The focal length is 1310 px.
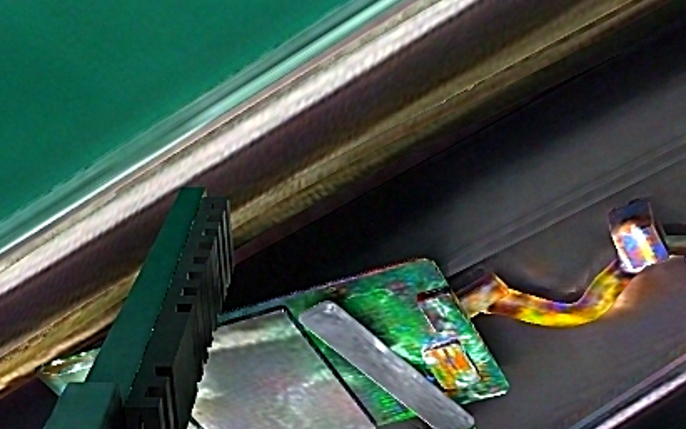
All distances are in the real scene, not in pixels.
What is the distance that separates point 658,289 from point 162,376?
0.160 metres

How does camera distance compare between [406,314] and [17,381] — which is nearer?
[406,314]

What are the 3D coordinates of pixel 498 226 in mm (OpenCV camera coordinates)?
(31, 2, 263)

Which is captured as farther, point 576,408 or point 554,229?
point 576,408

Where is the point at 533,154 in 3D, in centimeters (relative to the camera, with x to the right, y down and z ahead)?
(3.9, -1.2, 26.7)

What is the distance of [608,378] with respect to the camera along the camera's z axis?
31.2cm

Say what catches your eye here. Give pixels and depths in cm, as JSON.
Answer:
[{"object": "small black display screen", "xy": [683, 403], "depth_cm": 31.4}, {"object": "circuit board", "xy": [321, 384], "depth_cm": 29.2}, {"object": "orange flex cable", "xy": [483, 294], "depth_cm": 27.7}]

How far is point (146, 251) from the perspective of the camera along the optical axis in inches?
12.62

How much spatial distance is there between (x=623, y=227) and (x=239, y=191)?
93mm

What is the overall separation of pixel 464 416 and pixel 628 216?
0.213 ft

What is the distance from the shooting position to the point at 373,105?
290mm

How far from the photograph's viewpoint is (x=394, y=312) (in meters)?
0.276

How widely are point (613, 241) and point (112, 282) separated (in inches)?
4.85

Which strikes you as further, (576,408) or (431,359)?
(576,408)

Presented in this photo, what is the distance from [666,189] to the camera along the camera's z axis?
26.2 cm

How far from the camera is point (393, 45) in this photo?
0.298 m

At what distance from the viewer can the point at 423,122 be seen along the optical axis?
0.273m

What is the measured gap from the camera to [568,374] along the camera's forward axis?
12.25 inches
